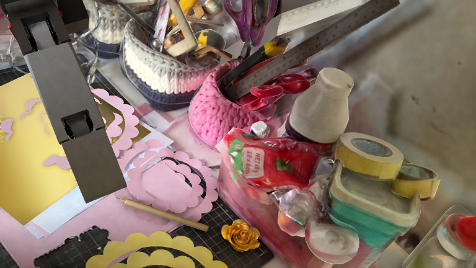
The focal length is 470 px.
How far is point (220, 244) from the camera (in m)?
0.545
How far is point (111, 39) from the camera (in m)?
0.743
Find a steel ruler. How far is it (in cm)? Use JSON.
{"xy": [271, 68], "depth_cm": 58.0}
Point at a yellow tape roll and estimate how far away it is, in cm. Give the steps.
Position in the image: (427, 187)
Edges: (397, 176), (436, 189)
Size in pixels = √((436 - 397)² + (189 - 176)²) = 41 px
Actual size ≈ 4.3 cm
Distance = focal length · actual size / size in pixels = 470 · 4.3 / 41 = 49.3 cm
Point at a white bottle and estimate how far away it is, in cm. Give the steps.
Position in the image: (309, 115)
Edges: (291, 107), (344, 130)
Size in pixels = √((344 - 291)² + (130 - 107)²) = 58 px
Actual size ≈ 6.5 cm
Distance = focal length · actual size / size in pixels = 470 · 6.5 / 58 = 52.7 cm
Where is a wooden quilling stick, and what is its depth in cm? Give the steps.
Position in the image: (133, 204)
Edges: (115, 197), (208, 229)
Size in pixels = √((208 - 115)² + (229 - 197)²) = 98 px
Actual size ≈ 11.6 cm
Distance = focal length · actual size / size in pixels = 470 · 11.6 / 98 = 55.6 cm
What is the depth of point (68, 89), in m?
0.361
